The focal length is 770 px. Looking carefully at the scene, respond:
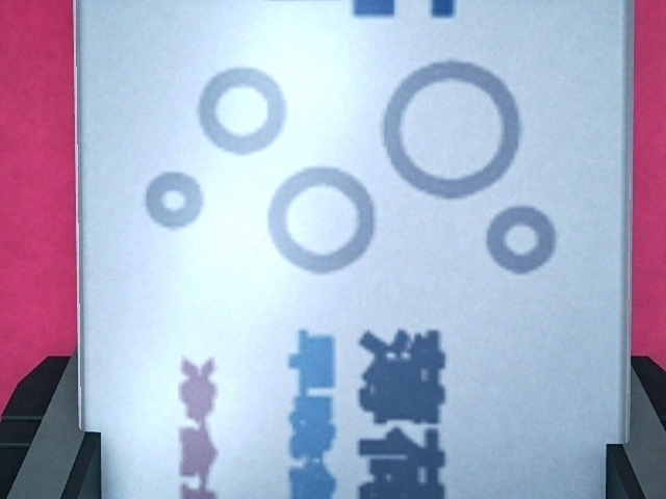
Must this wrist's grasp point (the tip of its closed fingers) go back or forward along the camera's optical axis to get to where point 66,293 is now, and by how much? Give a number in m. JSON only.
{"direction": "forward", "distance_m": 0.018}

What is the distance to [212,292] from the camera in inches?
3.06

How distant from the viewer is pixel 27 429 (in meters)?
0.084

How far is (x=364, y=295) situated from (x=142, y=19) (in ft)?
0.117

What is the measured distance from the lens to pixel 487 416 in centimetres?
7.7

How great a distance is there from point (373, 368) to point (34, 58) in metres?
0.076

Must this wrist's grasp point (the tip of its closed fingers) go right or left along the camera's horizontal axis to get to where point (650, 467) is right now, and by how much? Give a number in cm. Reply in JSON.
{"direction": "right", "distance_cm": 2.9}

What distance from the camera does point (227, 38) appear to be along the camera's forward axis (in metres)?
0.077

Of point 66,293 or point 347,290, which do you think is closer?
point 347,290

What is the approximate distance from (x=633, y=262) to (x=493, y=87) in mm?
56

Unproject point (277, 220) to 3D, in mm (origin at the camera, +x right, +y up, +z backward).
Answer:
(-6, 3, -77)

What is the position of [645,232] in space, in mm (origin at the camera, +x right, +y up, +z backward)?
(49, 3, -119)

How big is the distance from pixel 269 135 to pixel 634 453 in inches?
1.91

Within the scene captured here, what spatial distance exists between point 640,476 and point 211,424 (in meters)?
0.042

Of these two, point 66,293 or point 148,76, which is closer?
point 148,76

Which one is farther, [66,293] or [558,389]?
[66,293]

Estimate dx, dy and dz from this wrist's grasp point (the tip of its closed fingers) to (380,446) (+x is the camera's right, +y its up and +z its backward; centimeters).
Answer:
(0.3, -0.2, 2.3)

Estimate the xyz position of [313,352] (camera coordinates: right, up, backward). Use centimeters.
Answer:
(-0.2, -1.0, -7.8)

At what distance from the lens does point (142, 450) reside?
3.10 inches

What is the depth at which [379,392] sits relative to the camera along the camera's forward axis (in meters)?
0.078

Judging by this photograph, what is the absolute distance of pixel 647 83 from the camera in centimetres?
11.9

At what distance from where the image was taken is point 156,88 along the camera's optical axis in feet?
0.254

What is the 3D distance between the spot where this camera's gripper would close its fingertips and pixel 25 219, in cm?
5.7

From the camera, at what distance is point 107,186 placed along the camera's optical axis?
3.07 inches
